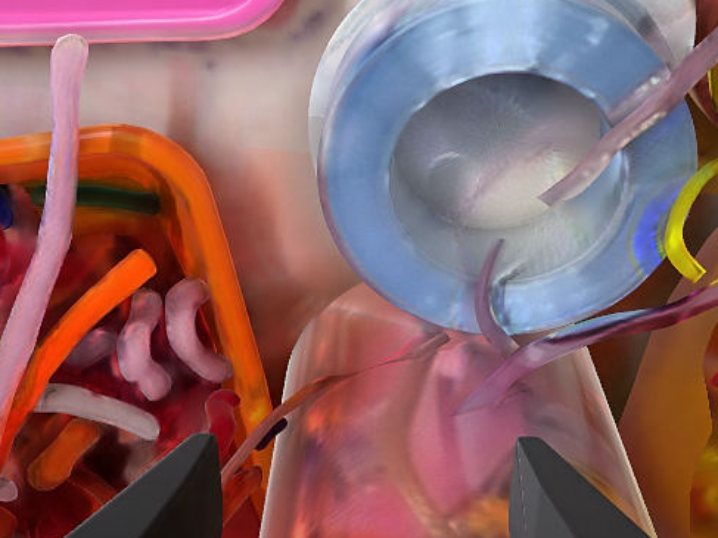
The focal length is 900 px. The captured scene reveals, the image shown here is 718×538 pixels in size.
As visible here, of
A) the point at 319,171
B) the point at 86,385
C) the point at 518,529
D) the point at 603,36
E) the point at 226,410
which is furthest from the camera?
the point at 86,385

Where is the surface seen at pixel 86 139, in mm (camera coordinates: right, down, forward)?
(-66, -32, 222)

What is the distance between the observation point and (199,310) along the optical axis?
259mm

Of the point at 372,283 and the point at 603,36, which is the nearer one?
the point at 603,36

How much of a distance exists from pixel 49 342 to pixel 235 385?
59 mm

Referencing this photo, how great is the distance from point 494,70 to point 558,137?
0.136 feet

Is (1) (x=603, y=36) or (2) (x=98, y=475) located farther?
(2) (x=98, y=475)

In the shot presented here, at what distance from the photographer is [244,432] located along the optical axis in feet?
0.909

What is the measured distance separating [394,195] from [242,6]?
0.057 m

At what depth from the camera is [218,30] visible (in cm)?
21.2

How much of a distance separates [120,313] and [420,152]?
94mm

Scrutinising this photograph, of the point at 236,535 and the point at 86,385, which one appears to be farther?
the point at 236,535

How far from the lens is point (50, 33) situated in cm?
21.5

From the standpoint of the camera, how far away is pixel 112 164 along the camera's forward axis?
0.794ft

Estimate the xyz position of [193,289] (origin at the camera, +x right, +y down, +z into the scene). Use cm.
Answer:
(-4.4, 0.6, 24.2)

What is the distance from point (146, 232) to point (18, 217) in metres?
0.034

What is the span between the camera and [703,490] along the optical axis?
211mm

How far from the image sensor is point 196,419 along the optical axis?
0.842 ft

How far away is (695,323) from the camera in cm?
22.1

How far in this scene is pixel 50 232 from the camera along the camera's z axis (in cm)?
20.9

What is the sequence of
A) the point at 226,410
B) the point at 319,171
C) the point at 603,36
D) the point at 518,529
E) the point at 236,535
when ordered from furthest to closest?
the point at 236,535, the point at 226,410, the point at 319,171, the point at 603,36, the point at 518,529

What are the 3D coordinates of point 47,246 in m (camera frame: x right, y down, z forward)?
(-0.072, -0.005, 0.210)

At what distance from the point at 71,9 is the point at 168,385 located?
0.099 m
